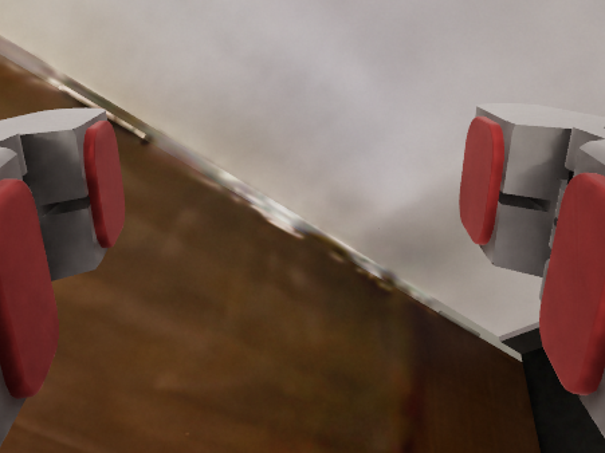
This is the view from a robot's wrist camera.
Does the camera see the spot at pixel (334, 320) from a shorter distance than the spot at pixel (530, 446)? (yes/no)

yes

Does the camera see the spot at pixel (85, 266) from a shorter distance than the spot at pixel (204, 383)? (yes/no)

yes

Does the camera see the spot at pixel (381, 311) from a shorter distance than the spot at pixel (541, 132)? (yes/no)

no

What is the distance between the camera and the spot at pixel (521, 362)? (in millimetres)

1120 mm

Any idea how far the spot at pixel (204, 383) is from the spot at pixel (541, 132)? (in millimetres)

556 mm

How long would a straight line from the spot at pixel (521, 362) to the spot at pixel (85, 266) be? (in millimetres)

1184 mm

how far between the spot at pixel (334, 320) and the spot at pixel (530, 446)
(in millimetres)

533 mm

